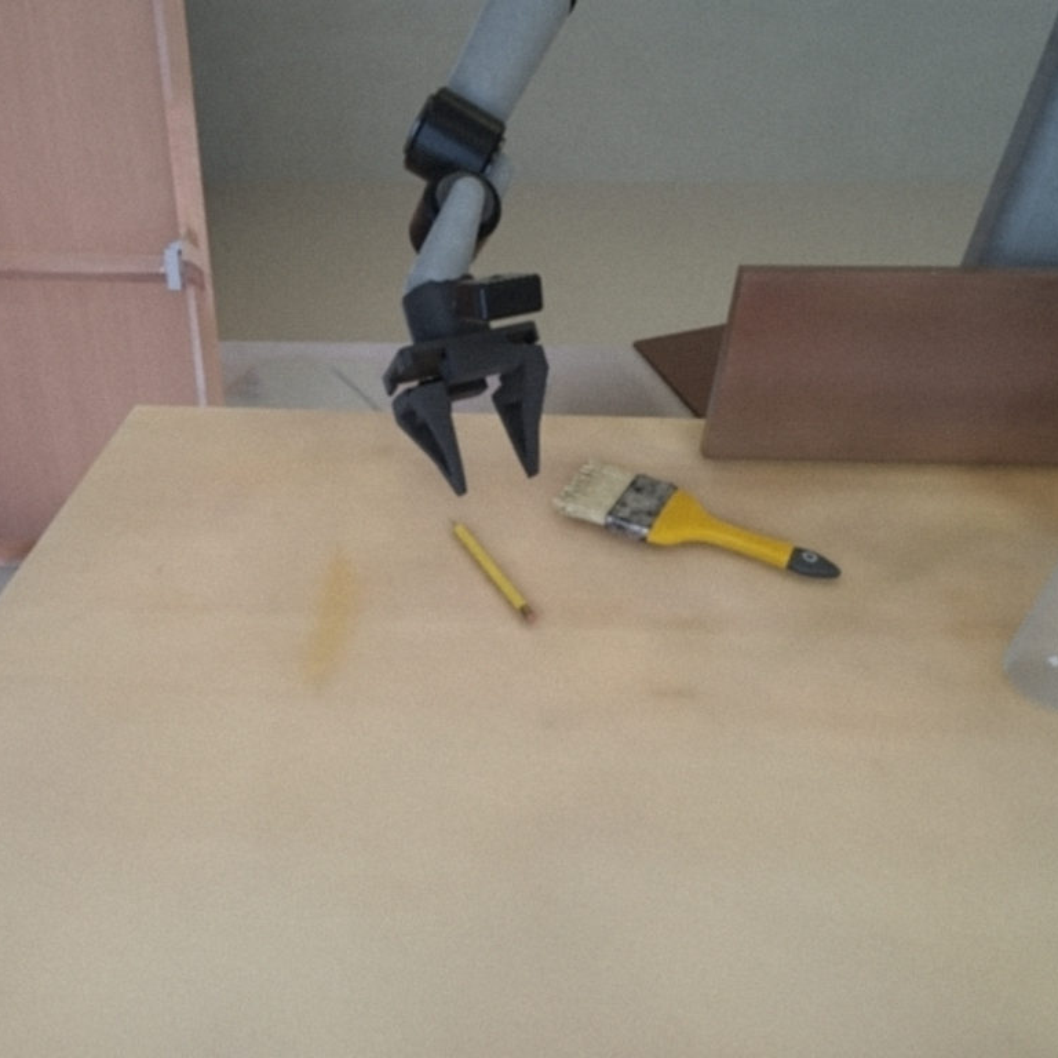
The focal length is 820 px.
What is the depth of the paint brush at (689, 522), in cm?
61.4
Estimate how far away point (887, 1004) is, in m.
0.372
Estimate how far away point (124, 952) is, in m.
0.396
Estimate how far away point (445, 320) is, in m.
0.556
